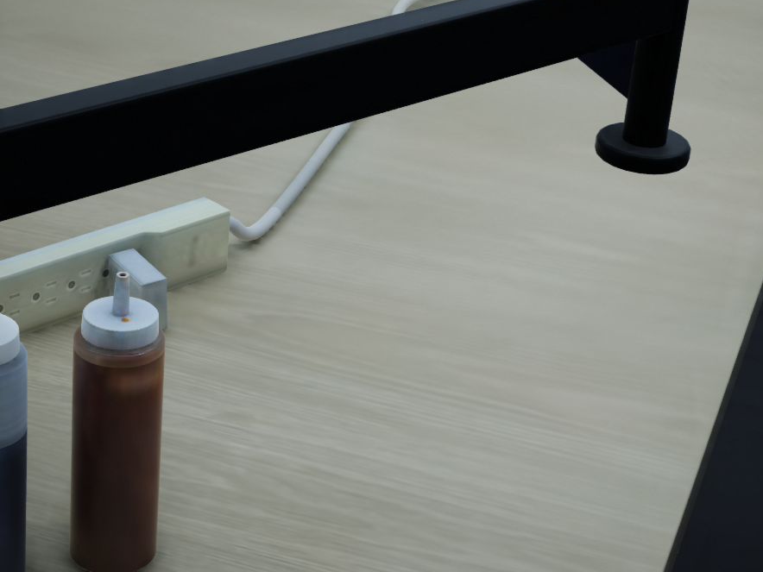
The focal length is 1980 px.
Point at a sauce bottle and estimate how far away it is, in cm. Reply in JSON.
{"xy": [121, 478], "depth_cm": 106.5}
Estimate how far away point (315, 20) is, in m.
1.934
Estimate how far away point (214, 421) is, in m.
1.250
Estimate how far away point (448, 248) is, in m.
1.507
